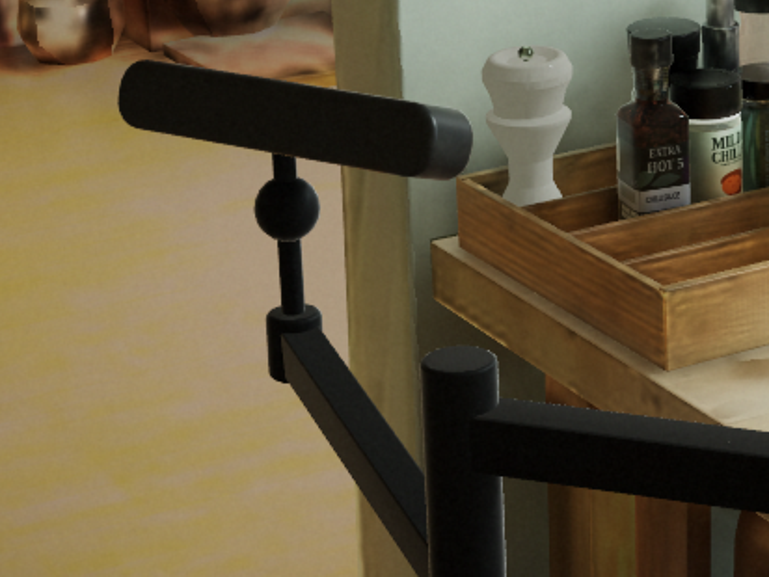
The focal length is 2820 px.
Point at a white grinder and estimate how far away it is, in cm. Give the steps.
Pixel: (535, 101)
Opposite edges: (487, 125), (567, 125)
Span in pixels = 567 - 487 = 80 px
Real span ~ 5.3 cm
Depth = focal length * real span / span in pixels = 2820 * 5.3 / 80 = 186.8 cm
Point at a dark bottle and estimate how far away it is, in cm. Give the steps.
Pixel: (658, 164)
Opposite edges: (616, 144), (688, 141)
Span in pixels = sqrt((688 - 616)**2 + (144 - 141)**2) = 72 px
Real span ~ 4.8 cm
Depth = focal length * real span / span in pixels = 2820 * 4.8 / 72 = 188.0 cm
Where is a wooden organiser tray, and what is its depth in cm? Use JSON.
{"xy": [669, 287], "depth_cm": 168.0}
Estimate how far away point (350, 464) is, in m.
1.118
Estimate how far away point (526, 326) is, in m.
1.816
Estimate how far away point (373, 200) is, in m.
1.964
